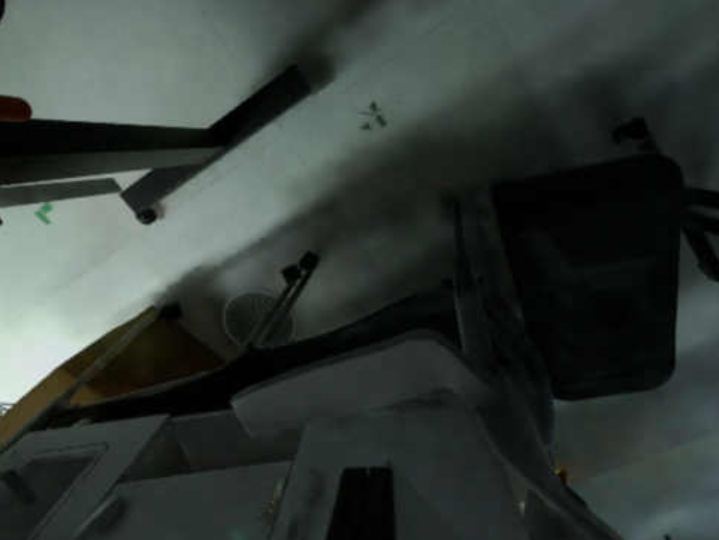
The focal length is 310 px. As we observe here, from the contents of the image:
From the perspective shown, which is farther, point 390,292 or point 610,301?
point 390,292

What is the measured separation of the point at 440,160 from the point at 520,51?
0.326 metres

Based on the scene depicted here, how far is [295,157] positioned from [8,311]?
1150 mm

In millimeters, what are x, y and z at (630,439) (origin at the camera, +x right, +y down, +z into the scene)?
(1023, 620, 1129)

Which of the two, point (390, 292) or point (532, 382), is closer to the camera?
point (532, 382)

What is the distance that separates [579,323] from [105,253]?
1.359 meters

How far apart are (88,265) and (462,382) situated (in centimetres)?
124.6

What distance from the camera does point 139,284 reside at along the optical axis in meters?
1.117

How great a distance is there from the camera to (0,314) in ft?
4.067

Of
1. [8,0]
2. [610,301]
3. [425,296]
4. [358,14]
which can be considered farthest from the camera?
[8,0]

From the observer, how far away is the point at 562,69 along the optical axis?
68.1 centimetres

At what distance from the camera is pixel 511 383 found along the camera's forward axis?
420 mm

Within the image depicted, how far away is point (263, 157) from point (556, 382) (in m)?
0.952

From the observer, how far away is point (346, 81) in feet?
2.527

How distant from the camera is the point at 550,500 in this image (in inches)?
9.08

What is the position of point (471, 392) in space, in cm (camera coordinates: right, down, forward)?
(11.8, 12.1, 32.2)

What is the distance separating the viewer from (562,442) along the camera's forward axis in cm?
117.4

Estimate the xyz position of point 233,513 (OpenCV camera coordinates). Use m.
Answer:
(-0.133, 0.266, 0.401)

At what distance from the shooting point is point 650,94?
2.206 ft

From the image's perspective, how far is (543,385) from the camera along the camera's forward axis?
1.820 feet

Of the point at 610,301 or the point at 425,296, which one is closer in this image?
the point at 425,296

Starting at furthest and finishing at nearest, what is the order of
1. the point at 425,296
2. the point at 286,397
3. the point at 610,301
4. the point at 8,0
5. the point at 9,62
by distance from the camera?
1. the point at 9,62
2. the point at 8,0
3. the point at 610,301
4. the point at 425,296
5. the point at 286,397

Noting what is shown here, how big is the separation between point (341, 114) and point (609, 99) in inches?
27.55
